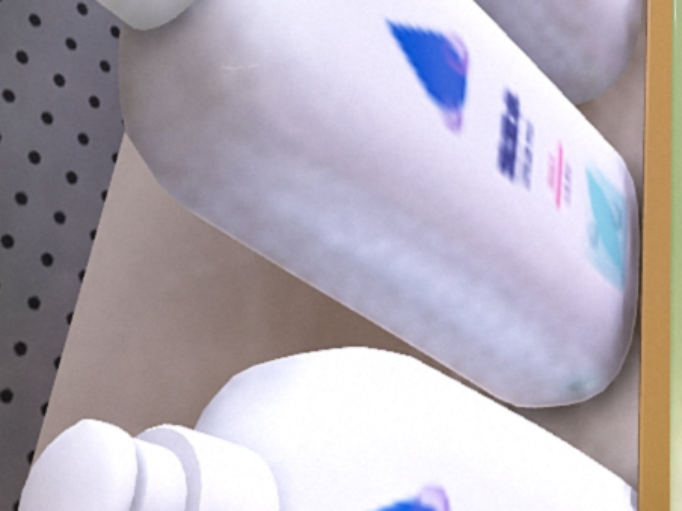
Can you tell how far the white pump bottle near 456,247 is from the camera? ~25.6 cm
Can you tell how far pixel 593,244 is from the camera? ~30.5 cm
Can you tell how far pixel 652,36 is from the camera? ~35.0 cm
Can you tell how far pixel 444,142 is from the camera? ~24.8 cm
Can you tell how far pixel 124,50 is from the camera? ~23.2 cm
